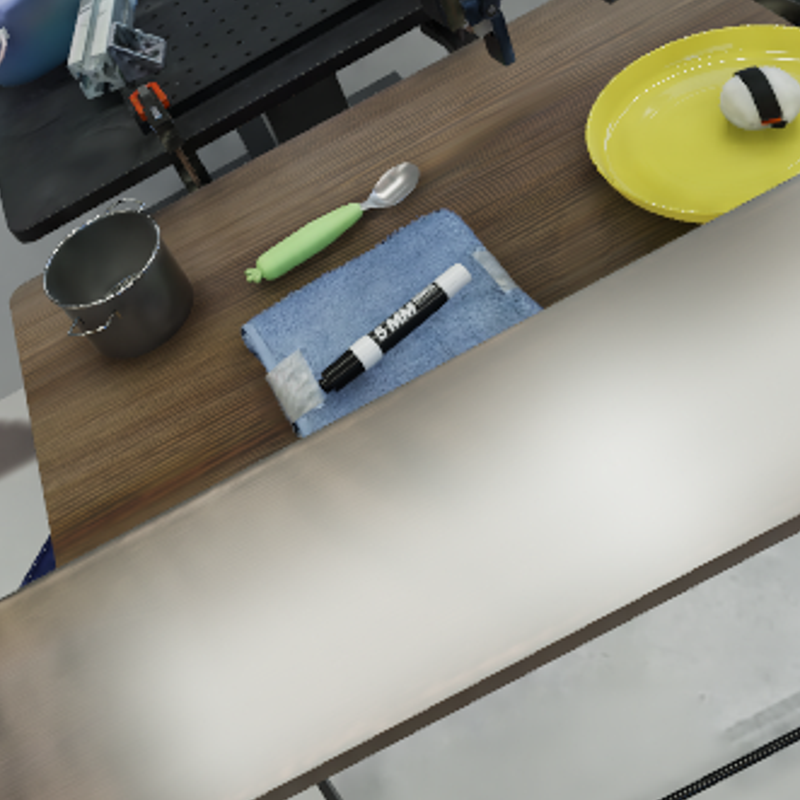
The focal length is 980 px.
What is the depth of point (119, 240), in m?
0.762
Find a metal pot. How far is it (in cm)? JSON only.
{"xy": [151, 303], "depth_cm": 70.2}
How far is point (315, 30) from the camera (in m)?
0.852
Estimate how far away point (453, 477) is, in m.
0.421
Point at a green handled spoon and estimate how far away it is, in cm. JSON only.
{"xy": [317, 230], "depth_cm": 71.9}
